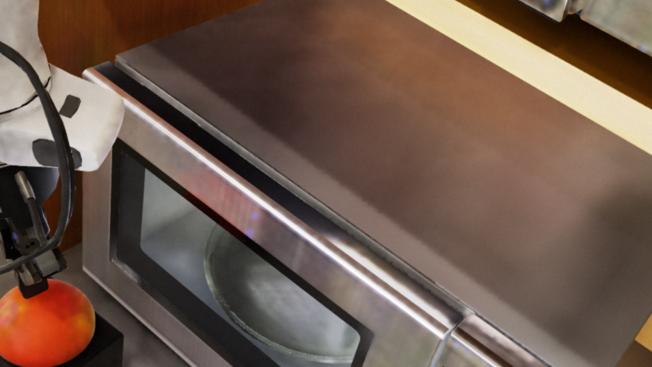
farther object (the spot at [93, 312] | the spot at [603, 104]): spot at [93, 312]
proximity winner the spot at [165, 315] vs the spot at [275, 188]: spot at [275, 188]
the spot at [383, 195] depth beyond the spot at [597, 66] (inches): 11.3
